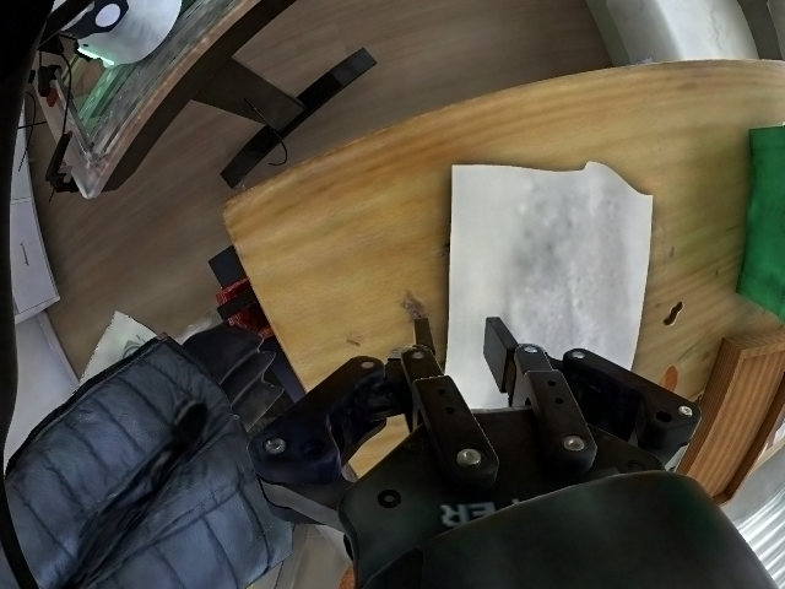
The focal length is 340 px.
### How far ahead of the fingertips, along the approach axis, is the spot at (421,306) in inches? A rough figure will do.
1 inch

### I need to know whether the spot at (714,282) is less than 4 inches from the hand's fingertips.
no

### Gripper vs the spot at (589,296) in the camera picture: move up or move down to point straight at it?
up

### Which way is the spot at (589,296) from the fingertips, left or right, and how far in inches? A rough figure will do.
3 inches to the right

